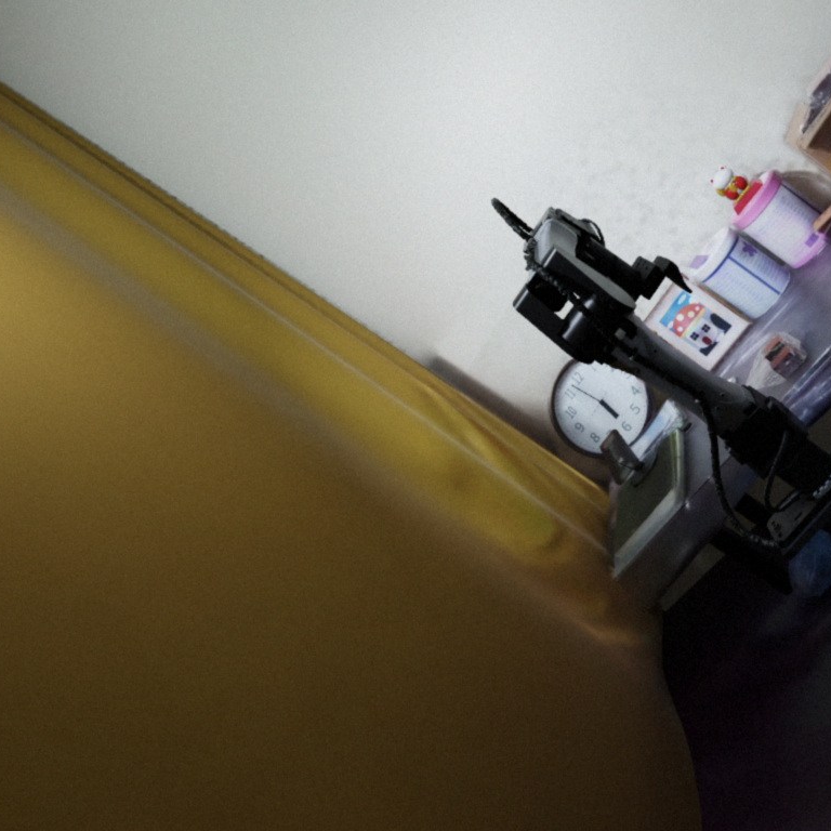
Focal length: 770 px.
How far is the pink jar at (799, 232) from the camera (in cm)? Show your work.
True size ≈ 14.4 cm
Endpoints: (766, 207), (821, 248)
Size in the image = √((821 − 766)² + (248 − 207)²) = 69 px
Depth = focal length × true size ÷ size in the image = 770 × 14.4 ÷ 69 = 160.7 cm
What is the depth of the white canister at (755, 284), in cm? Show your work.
True size ≈ 14.2 cm
Endpoints: (723, 260), (775, 299)
Size in the image = √((775 − 723)² + (299 − 260)²) = 65 px
Depth = focal length × true size ÷ size in the image = 770 × 14.2 ÷ 65 = 168.2 cm
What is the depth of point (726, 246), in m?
1.614
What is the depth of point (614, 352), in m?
0.934
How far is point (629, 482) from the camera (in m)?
1.698
